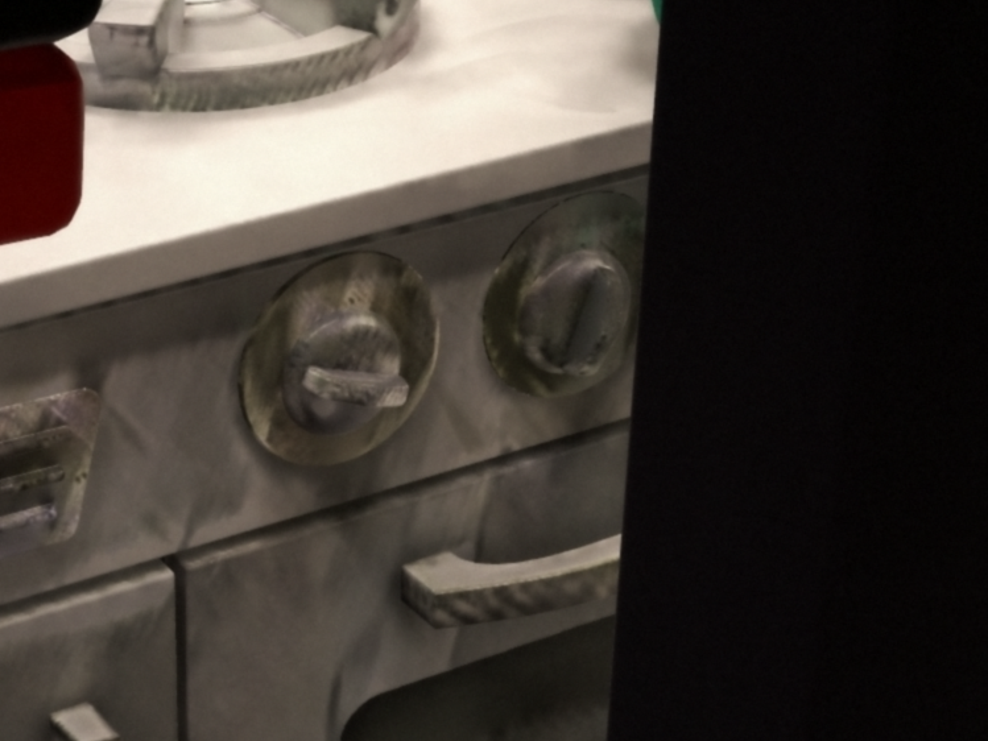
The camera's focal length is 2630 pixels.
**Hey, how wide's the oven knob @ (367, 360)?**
It's about 3.4 cm across.

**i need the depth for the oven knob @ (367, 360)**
Estimated at 65.8 cm.

